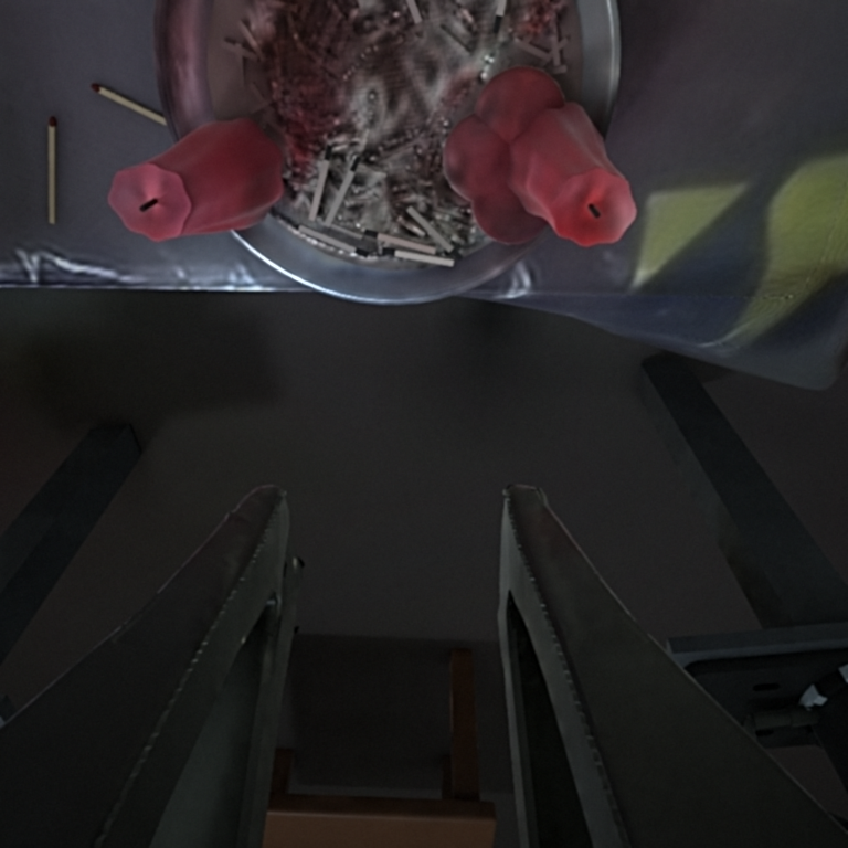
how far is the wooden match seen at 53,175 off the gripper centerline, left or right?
145 mm left
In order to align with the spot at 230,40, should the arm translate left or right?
left
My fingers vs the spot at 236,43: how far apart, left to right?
56 mm left
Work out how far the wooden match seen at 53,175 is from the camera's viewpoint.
288 mm
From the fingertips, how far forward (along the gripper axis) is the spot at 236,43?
182 mm
